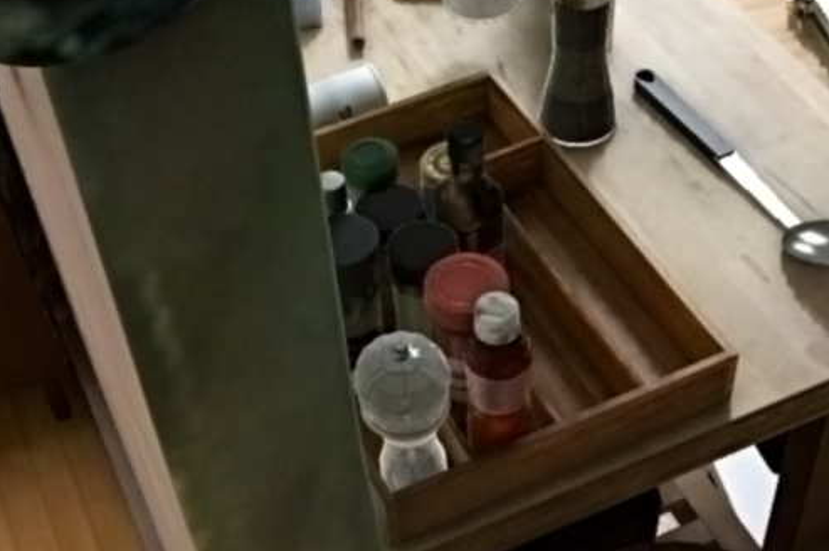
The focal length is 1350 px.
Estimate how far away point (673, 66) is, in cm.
119.5
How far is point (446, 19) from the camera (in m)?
1.26
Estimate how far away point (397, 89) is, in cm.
120.1
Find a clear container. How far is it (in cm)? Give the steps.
Location: (397, 387)
Opposite edges: (365, 421), (448, 393)
Apparent size = sqrt((448 - 365)^2 + (421 - 393)^2) = 88 px
Physical size: about 5.7 cm
Depth = focal length * physical size / apparent size = 1350 * 5.7 / 88 = 87.4 cm
